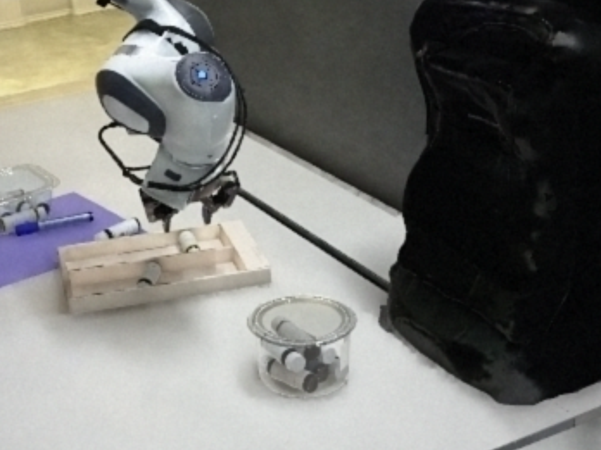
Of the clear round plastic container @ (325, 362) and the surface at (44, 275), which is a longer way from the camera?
surface at (44, 275)

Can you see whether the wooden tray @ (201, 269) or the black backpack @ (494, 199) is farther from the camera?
wooden tray

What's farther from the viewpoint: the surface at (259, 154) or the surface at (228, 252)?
surface at (259, 154)

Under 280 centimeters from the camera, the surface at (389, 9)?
yes

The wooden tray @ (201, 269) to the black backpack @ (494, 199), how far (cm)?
50

